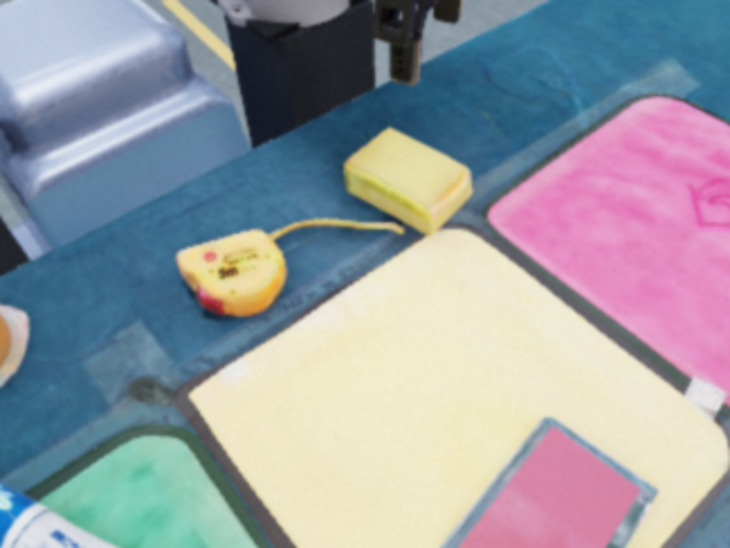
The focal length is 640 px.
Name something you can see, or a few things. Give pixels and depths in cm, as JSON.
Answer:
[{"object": "yellow tape measure", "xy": [245, 290], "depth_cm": 49.2}, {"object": "yellow sponge", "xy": [396, 162], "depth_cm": 56.9}, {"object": "toothpaste tube", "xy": [19, 544], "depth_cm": 36.7}]

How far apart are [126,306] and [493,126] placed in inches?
15.46

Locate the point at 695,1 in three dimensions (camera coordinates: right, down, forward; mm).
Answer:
(419, -345, 799)

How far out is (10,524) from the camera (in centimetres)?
37.5

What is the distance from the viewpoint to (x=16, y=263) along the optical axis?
0.707m

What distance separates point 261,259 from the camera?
511 mm

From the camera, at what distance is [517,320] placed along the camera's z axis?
0.496 meters

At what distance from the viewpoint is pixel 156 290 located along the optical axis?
1.737 feet

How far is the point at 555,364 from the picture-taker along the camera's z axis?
18.50 inches

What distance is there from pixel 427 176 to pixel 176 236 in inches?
8.98

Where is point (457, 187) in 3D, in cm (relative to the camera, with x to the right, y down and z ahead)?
(8.1, -7.5, 55.3)

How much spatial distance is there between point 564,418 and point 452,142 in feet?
1.016

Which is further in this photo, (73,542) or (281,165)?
(281,165)

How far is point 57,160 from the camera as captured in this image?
27.66 inches

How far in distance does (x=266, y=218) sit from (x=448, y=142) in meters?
0.201

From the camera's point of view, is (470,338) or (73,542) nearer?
(73,542)

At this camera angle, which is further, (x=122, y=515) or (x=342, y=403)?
(x=342, y=403)

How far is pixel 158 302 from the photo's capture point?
0.522 metres
